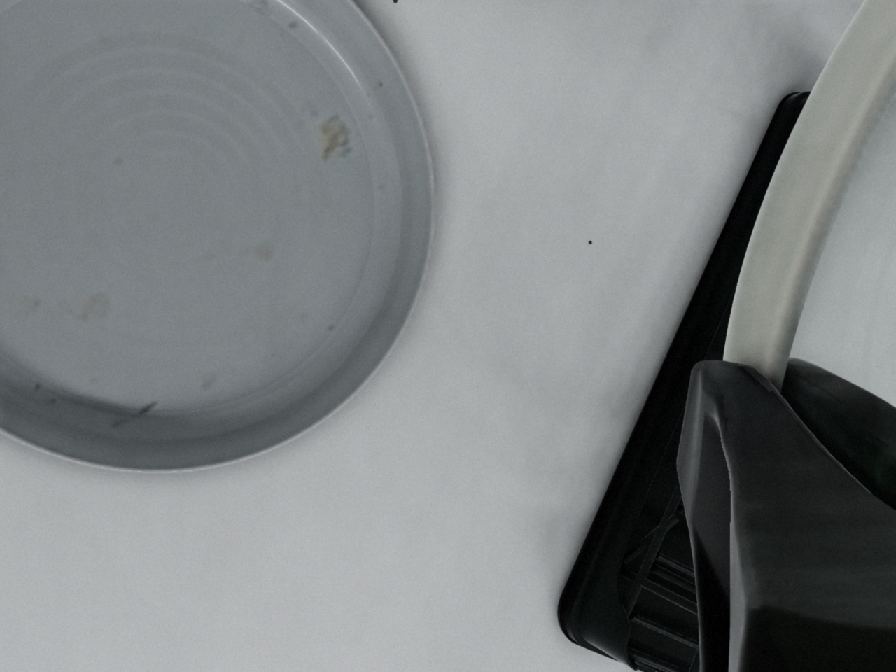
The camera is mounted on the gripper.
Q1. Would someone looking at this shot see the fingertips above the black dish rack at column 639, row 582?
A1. Yes

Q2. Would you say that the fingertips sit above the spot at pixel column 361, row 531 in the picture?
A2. Yes

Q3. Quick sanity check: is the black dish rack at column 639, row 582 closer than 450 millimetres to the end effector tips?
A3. Yes

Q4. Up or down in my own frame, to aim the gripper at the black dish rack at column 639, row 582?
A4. Down

